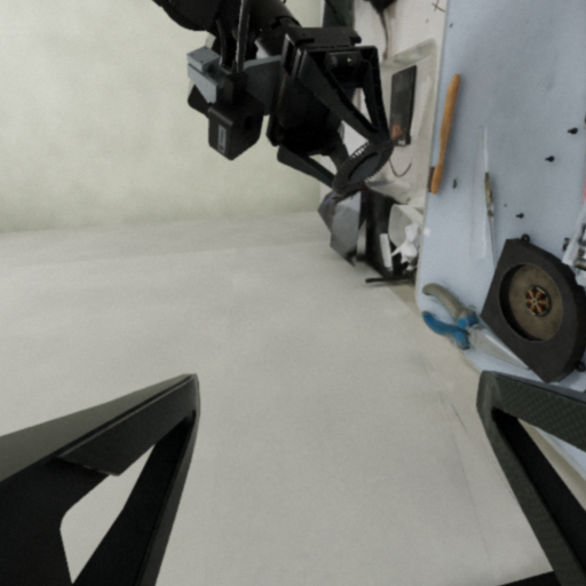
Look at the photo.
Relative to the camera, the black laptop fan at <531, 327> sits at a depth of 0.267 meters.
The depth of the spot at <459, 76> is 0.305 meters.
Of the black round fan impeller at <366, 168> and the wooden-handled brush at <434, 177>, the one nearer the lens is the black round fan impeller.
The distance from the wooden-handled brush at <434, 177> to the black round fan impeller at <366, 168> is 0.141 meters.
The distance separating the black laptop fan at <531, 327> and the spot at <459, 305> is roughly 0.086 meters.
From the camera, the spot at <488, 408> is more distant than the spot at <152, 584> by 0.022 meters.
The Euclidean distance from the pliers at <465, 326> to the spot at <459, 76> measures 0.248 meters.
